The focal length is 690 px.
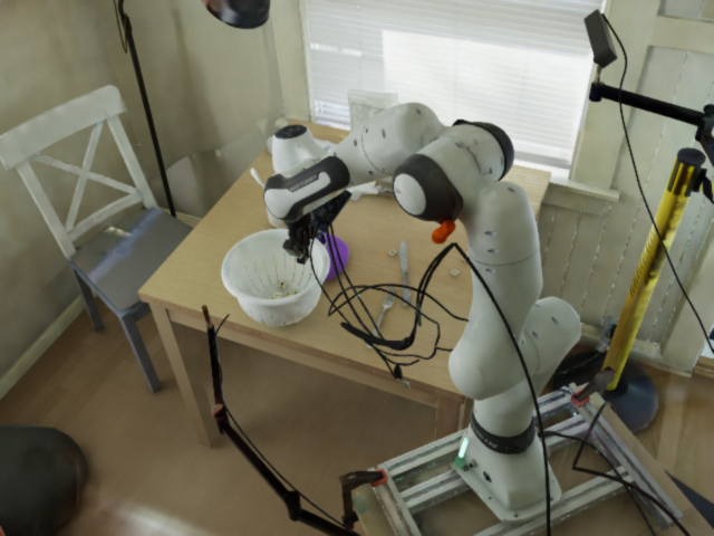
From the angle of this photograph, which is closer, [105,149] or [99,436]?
[99,436]

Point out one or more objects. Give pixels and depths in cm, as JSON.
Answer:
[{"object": "chair", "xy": [112, 267], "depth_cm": 234.6}, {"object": "white colander", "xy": [249, 303], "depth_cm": 158.9}, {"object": "pale rectangular panel", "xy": [379, 96], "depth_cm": 215.8}]

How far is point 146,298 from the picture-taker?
185.4cm

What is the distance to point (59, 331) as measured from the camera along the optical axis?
108.24 inches

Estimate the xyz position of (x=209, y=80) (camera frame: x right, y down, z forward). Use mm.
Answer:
(-542, -685, 2538)

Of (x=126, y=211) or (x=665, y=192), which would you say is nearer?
(x=665, y=192)

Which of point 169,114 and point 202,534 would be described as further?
point 169,114

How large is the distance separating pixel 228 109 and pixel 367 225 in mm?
915

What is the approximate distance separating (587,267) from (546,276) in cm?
15.8

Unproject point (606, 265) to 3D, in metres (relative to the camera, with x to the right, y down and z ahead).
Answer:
(0.846, -0.009, 2.349)

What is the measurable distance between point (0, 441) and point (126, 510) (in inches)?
17.90

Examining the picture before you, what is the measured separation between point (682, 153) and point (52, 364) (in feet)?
7.485

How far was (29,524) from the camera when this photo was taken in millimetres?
2056

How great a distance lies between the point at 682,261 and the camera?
7.269 ft

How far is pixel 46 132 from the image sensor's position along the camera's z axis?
87.65 inches

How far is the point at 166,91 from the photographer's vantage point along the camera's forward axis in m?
2.654

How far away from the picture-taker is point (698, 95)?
1.841 metres

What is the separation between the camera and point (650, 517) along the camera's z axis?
4.481 ft
